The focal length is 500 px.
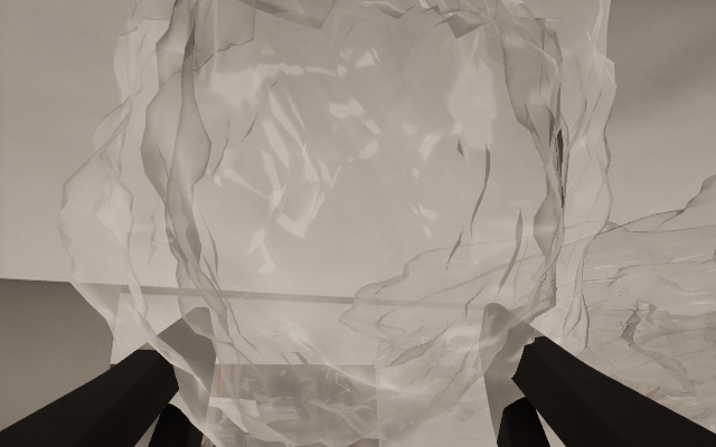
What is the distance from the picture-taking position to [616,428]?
0.064m

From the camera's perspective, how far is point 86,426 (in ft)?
0.214

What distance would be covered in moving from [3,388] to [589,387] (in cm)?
28.3

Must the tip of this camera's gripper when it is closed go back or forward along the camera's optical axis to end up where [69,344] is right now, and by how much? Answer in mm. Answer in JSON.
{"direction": "forward", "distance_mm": 150}

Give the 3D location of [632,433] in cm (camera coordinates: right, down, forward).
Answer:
(3.5, 2.6, 6.3)

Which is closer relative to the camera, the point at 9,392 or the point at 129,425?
the point at 129,425

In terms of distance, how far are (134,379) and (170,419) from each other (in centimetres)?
2.7

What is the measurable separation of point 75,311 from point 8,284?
0.036 meters

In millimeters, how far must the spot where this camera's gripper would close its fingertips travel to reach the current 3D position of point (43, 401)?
220

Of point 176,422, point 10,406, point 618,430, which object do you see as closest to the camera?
point 618,430

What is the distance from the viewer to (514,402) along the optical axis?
0.337 feet

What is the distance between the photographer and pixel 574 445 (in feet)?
0.239

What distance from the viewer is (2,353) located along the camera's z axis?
256 millimetres

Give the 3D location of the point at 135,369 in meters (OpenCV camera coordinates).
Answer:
(-0.036, 0.024, 0.081)

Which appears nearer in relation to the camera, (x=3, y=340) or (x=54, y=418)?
(x=54, y=418)

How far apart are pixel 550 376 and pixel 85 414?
0.226ft

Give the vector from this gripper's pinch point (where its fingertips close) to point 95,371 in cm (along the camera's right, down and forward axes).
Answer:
(-13.8, 5.6, 15.0)

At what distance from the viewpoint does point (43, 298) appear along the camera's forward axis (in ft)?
0.887

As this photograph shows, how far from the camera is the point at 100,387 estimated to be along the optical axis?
0.075 metres

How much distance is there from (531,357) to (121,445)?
6.7 cm

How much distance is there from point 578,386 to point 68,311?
276 millimetres

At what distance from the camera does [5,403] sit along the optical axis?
249 millimetres

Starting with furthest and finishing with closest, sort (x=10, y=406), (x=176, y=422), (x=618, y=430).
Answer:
(x=10, y=406) > (x=176, y=422) > (x=618, y=430)

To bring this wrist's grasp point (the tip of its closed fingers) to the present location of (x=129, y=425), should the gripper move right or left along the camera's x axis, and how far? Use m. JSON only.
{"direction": "left", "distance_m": 0.032}

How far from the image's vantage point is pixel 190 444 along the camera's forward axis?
100 millimetres

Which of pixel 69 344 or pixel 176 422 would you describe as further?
pixel 69 344

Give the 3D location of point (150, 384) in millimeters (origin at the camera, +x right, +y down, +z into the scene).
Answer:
(-34, 26, 81)
